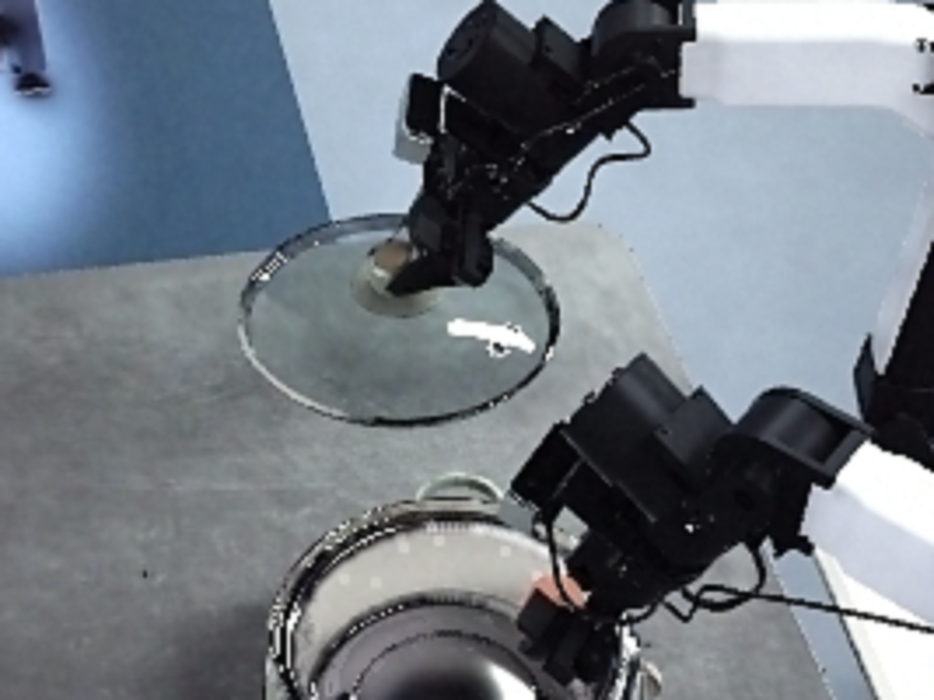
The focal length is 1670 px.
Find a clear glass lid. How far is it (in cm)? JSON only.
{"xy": [449, 348], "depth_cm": 119.4}
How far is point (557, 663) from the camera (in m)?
0.922
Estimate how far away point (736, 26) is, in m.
1.053
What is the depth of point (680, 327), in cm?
267.5
